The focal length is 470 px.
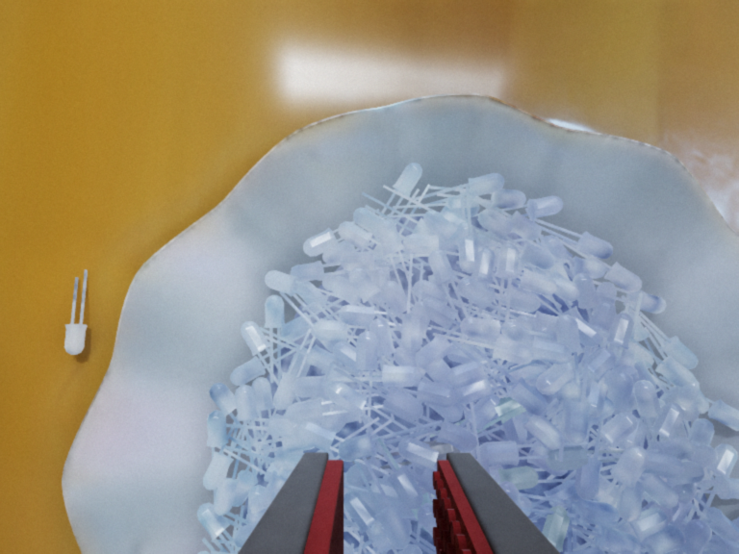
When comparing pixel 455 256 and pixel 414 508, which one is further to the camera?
pixel 455 256

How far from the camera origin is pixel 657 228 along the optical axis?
0.126 m

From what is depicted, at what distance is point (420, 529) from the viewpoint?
0.107m

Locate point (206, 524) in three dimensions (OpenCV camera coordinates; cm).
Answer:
(-4.1, 6.2, 11.7)

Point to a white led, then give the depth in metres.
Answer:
(74, 330), 0.134 metres

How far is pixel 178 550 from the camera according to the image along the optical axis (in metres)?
0.120

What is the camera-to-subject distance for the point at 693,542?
0.355 feet

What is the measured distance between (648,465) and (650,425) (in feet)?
0.047

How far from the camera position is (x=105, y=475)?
11.0cm

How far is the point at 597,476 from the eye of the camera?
104 mm

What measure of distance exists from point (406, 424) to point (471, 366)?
0.022m

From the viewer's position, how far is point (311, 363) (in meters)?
0.118

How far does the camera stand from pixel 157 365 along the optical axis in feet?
0.398

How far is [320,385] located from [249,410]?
2.2cm

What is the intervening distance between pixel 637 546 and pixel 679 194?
0.085 meters

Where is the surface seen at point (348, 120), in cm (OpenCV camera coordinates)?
(-0.5, -4.0, 12.0)
